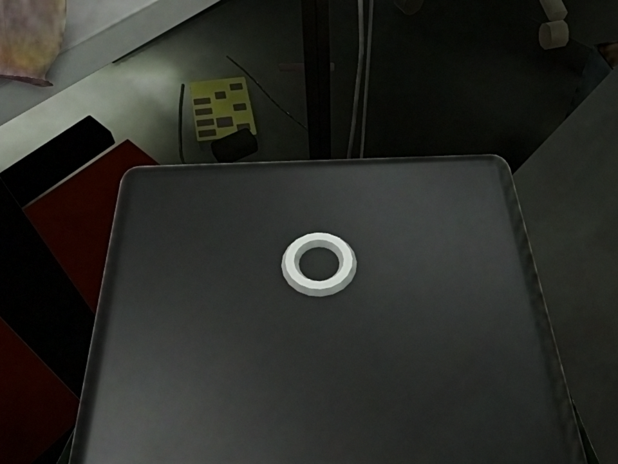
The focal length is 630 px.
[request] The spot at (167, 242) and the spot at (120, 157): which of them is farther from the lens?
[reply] The more distant is the spot at (120, 157).
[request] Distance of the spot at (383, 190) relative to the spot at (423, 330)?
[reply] It comes to 2.9 cm.
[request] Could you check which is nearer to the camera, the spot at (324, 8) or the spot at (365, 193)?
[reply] The spot at (365, 193), I think.
